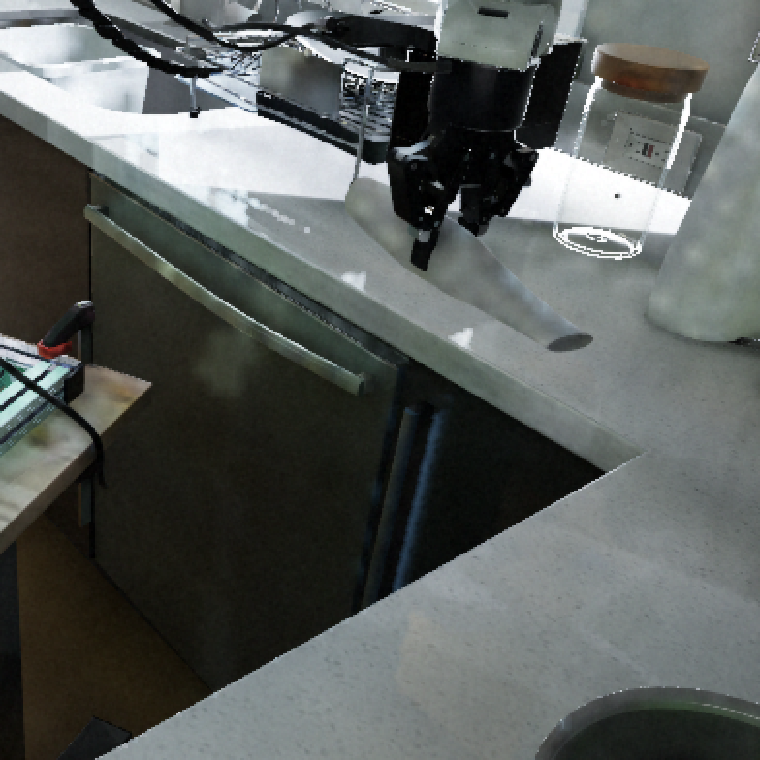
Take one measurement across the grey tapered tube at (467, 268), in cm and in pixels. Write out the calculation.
True span ≈ 4.8 cm
Opposite edges: (451, 296), (482, 244)
Apparent span = √((482 - 451)² + (296 - 244)²) = 61 px
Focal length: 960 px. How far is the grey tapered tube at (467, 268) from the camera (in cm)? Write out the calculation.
Distance = focal length × true span / apparent span = 960 × 4.8 / 61 = 75.5 cm
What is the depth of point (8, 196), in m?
1.57
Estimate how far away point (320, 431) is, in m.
1.11
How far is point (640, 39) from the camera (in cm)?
133.2
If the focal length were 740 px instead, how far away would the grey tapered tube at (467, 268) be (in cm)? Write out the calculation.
Distance = focal length × true span / apparent span = 740 × 4.8 / 61 = 58.2 cm
